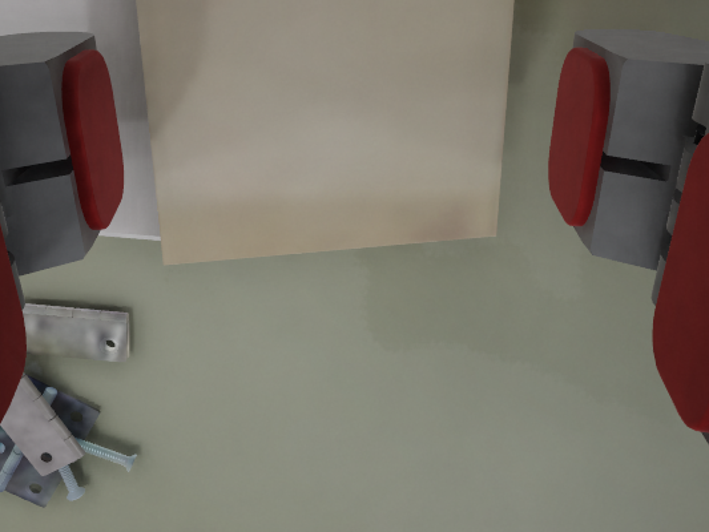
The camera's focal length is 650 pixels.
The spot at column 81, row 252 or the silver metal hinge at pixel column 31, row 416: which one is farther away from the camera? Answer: The silver metal hinge at pixel column 31, row 416
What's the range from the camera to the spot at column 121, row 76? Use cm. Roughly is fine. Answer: 16 centimeters
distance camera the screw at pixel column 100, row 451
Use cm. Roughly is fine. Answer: 24 centimeters
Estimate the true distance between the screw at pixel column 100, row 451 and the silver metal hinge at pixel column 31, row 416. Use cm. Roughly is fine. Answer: 3 centimeters
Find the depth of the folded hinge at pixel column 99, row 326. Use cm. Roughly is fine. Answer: 23 centimeters
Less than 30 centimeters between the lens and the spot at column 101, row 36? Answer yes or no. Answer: Yes
